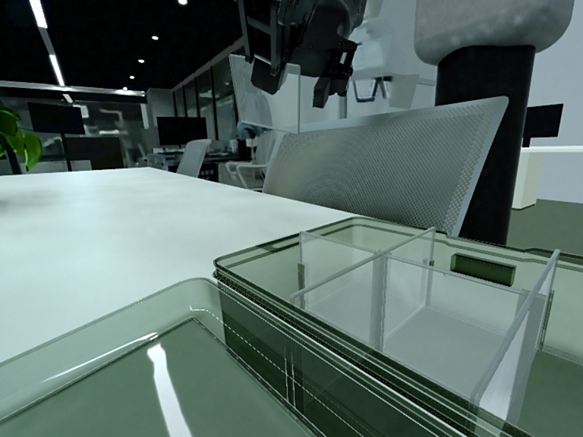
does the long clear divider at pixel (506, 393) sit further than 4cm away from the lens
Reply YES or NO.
YES
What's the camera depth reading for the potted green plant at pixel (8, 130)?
54.9cm
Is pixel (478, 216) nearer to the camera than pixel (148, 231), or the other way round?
Pixel (148, 231)
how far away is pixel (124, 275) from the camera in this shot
23.2cm
